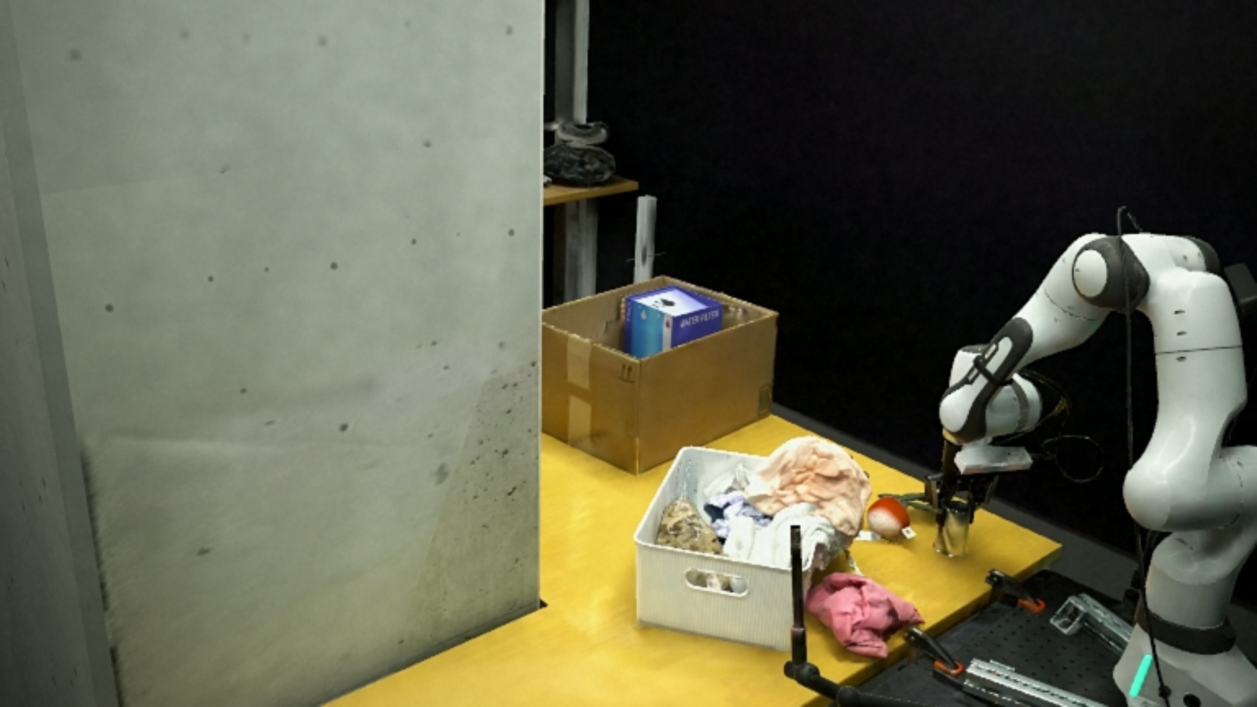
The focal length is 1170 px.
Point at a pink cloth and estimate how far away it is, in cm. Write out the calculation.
Location: (866, 616)
Opposite edges: (826, 576), (890, 636)
Size in the image = sqrt((890 - 826)**2 + (636 - 576)**2) = 88 px
Physical size ~ 14.8 cm
Depth = focal length * physical size / size in the image = 1170 * 14.8 / 88 = 196.8 cm
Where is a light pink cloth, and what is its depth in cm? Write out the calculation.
Location: (815, 477)
Opposite edges: (756, 467), (870, 495)
Size in the image = sqrt((870 - 756)**2 + (495 - 467)**2) = 117 px
Physical size ~ 20.2 cm
Depth = focal length * physical size / size in the image = 1170 * 20.2 / 117 = 202.0 cm
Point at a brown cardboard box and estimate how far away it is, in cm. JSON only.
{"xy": [724, 398], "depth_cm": 261.4}
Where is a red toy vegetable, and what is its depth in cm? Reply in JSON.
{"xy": [884, 519], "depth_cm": 223.7}
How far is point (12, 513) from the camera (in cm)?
165.7
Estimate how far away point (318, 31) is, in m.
1.426
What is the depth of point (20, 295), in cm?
134.5
